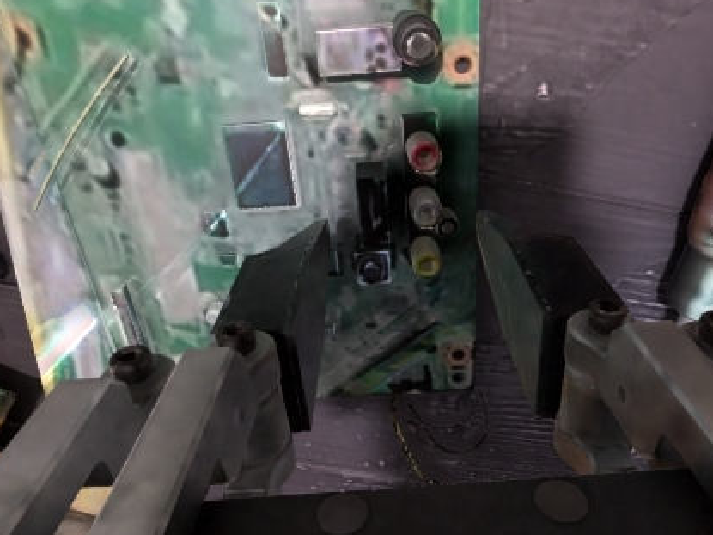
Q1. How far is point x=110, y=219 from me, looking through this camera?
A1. That's 16.5 centimetres.

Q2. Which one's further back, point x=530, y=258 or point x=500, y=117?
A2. Point x=500, y=117 lies farther out.

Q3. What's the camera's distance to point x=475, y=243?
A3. The depth is 16.7 centimetres.

